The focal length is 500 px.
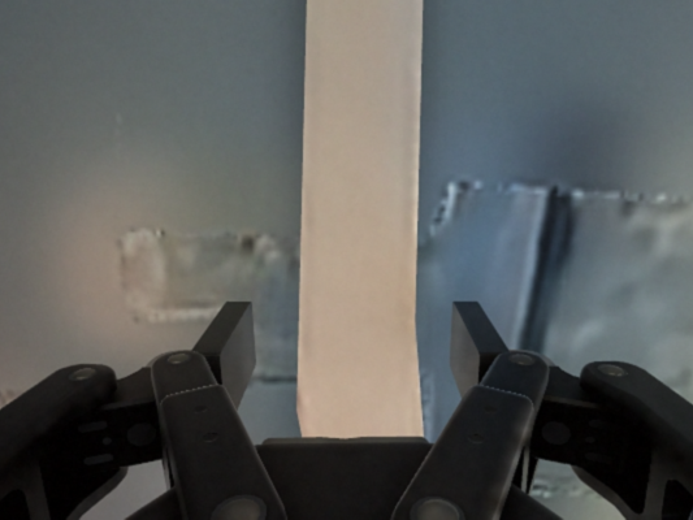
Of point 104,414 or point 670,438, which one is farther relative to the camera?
point 104,414

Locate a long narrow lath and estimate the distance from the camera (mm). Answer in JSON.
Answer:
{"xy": [358, 246], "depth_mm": 151}

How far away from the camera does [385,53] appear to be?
0.137 m

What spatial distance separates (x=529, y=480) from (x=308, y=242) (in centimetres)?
8.6

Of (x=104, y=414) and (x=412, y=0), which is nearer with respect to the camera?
(x=104, y=414)

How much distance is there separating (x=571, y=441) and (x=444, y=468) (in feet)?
0.162

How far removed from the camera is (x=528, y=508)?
0.234ft

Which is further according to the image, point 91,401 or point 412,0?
point 412,0

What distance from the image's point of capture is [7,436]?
0.087 m

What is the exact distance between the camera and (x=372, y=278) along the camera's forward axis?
154 mm

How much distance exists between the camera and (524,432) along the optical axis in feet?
0.270

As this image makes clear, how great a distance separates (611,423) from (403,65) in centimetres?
10.3

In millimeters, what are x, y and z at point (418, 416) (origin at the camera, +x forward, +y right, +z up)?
(166, 24, -52)

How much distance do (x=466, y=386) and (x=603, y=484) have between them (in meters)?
0.040

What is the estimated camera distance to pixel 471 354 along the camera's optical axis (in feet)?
0.419

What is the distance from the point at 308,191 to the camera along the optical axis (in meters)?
0.147

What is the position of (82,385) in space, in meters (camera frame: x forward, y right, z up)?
(0.104, -0.054, -0.026)

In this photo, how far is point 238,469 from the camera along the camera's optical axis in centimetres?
7.1
